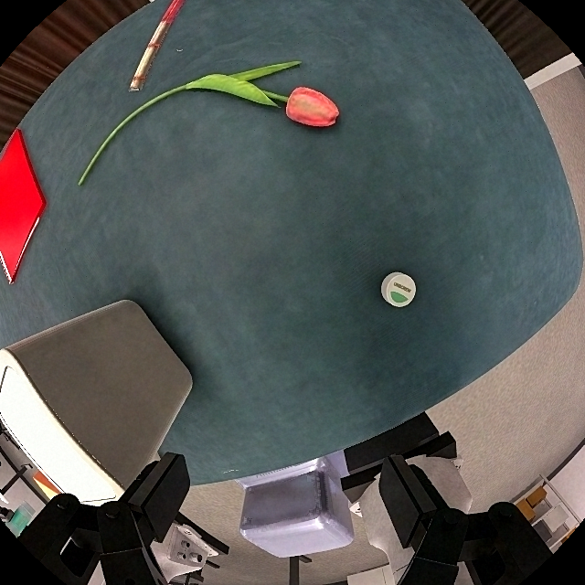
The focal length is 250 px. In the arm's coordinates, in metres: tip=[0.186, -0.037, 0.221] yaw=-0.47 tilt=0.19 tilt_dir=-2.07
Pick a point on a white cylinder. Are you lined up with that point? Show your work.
White cylinder: pixel (403, 293)
Where the gripper would land: (289, 339)
Offset right in the image ~ 0.107 m
Offset up in the image ~ 0.049 m
Image right, in the arm's axes = (cos(yaw), sin(yaw)) = (cos(-0.47), sin(-0.47)) = (0.892, -0.453)
Image up, in the arm's axes = (-sin(yaw), cos(yaw)) = (0.453, 0.892)
Move = offset right * image right + offset up * image up = 0.107 * (0.892, -0.453) + 0.049 * (0.453, 0.892) = (0.118, -0.005) m
Goal = tip + move = (0.186, -0.037) + (0.118, -0.005) = (0.304, -0.042) m
Distance to move = sqrt(0.118**2 + (-0.005)**2) = 0.118 m
Lined up (within 0.02 m)? 0.118 >= 0.02, so no
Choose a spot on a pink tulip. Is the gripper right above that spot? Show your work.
Pink tulip: pixel (303, 101)
Where the gripper would land: (289, 339)
Offset right in the image ~ 0.012 m
Offset up in the image ~ 0.216 m
Image right, in the arm's axes = (cos(yaw), sin(yaw)) = (cos(-0.47), sin(-0.47)) = (0.892, -0.453)
Image up, in the arm's axes = (-sin(yaw), cos(yaw)) = (0.453, 0.892)
Move = offset right * image right + offset up * image up = 0.012 * (0.892, -0.453) + 0.216 * (0.453, 0.892) = (0.109, 0.187) m
Goal = tip + move = (0.186, -0.037) + (0.109, 0.187) = (0.295, 0.150) m
Distance to move = sqrt(0.109**2 + 0.187**2) = 0.216 m
Lined up (within 0.02 m)? 0.216 >= 0.02, so no
